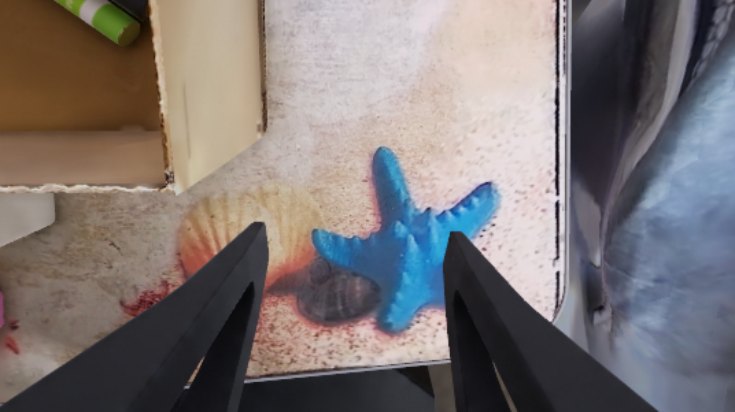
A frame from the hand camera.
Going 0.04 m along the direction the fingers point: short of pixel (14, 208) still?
Yes

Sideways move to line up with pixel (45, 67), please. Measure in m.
Left 0.168 m

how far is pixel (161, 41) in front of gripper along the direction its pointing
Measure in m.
0.035 m

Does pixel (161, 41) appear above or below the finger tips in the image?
Above

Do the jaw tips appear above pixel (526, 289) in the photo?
Yes

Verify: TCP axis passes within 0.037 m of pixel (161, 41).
No

